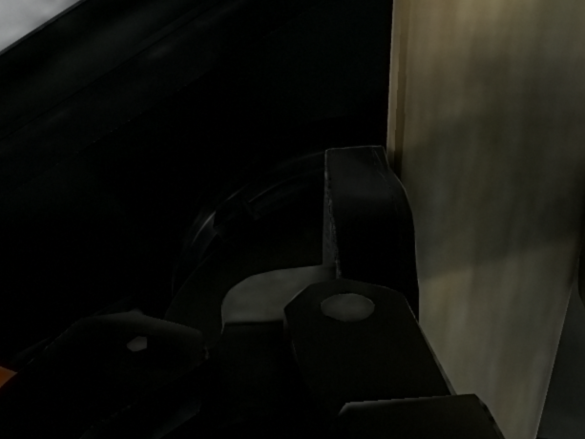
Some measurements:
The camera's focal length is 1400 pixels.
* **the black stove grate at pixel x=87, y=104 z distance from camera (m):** 0.355
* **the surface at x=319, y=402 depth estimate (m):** 0.112
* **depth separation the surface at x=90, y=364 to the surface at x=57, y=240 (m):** 0.329
